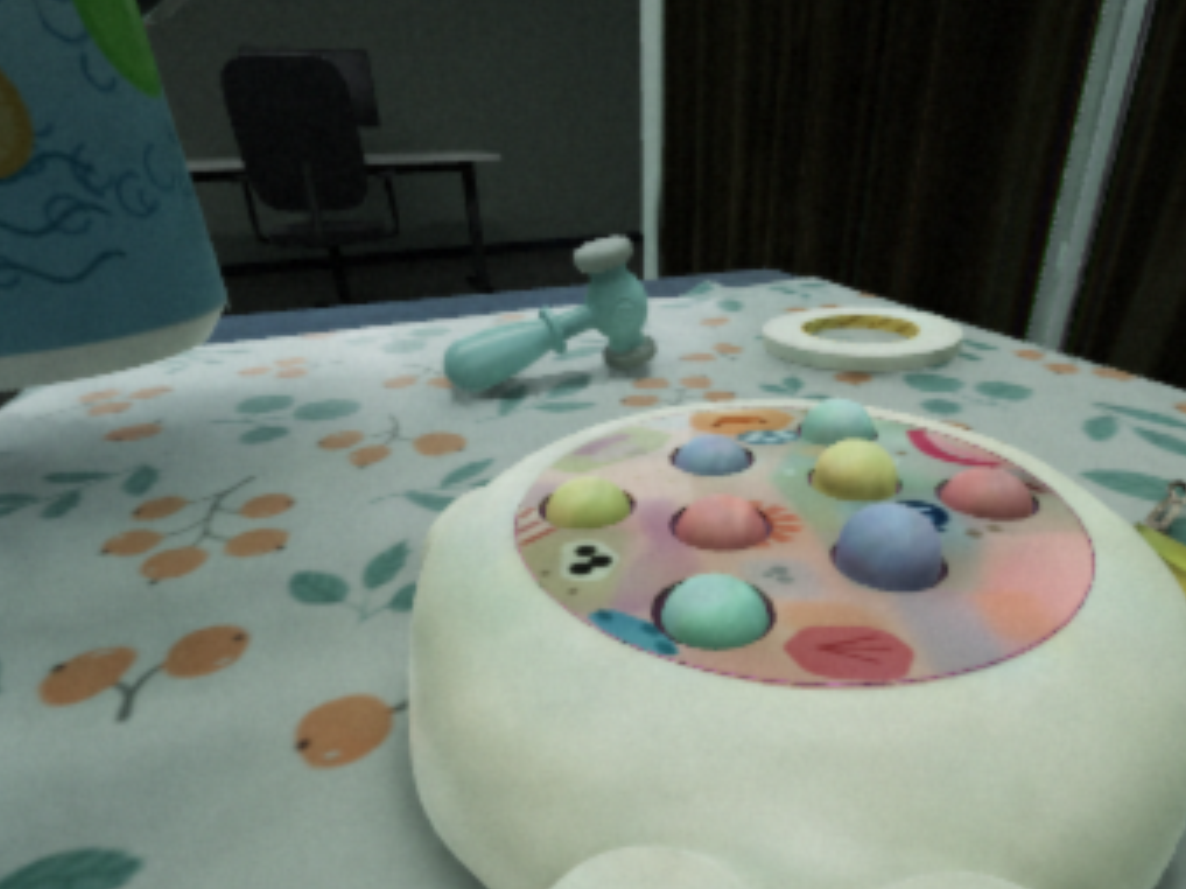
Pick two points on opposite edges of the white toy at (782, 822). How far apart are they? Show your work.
True size ≈ 13.7 cm
Edge pixels: (413, 776), (1164, 870)
Apparent size = √((1164 - 413)² + (870 - 776)²) = 757 px
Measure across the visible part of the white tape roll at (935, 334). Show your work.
True size ≈ 12.3 cm
Edge pixels: (763, 339), (961, 339)
Apparent size = 961 - 763 = 198 px
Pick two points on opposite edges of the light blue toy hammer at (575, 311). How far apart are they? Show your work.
True size ≈ 10.7 cm
Edge pixels: (462, 336), (646, 297)
Apparent size = √((646 - 462)² + (336 - 297)²) = 188 px
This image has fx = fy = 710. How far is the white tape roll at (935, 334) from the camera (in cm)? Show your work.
Depth = focal length × true size / apparent size = 710 × 12.3 / 198 = 44.1 cm
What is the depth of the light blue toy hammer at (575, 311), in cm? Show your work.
Depth = focal length × true size / apparent size = 710 × 10.7 / 188 = 40.4 cm
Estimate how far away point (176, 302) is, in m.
0.12
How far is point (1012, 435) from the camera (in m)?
0.34
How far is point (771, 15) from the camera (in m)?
0.81
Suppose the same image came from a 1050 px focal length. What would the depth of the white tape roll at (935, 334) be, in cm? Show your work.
Depth = focal length × true size / apparent size = 1050 × 12.3 / 198 = 65.2 cm
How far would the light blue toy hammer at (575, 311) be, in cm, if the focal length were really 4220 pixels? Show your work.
Depth = focal length × true size / apparent size = 4220 × 10.7 / 188 = 240.2 cm
